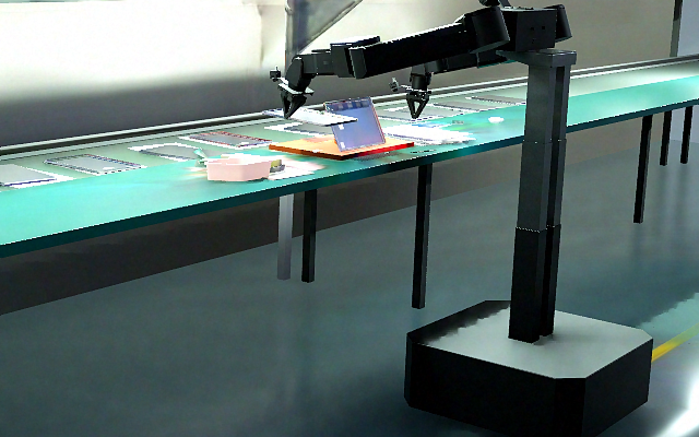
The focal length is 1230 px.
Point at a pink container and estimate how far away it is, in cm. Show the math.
Pixel: (251, 170)
Edge pixels: (206, 169), (269, 169)
Apparent size = 269 − 206 = 63 px
True size ≈ 18.8 cm
Distance from the camera = focal length × true size ÷ apparent size = 1230 × 18.8 ÷ 63 = 367.0 cm
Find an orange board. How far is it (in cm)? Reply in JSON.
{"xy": [295, 148], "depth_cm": 397.3}
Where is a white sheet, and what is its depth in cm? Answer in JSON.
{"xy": [427, 131], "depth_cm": 440.6}
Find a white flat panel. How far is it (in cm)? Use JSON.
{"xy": [315, 115], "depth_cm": 383.0}
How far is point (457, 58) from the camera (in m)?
4.17
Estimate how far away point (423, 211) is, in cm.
480.6
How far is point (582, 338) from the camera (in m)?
3.81
